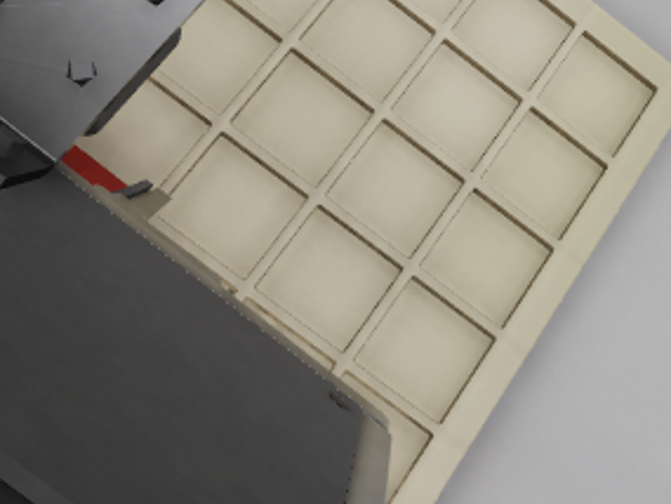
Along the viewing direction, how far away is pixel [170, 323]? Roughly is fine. 6 in.
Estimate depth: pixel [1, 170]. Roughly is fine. 6 in.
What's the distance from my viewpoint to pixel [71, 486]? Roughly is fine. 4 in.
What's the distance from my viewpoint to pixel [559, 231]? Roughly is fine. 12 in.
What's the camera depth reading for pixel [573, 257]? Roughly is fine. 12 in.
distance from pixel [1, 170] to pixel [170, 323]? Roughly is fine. 1 in.
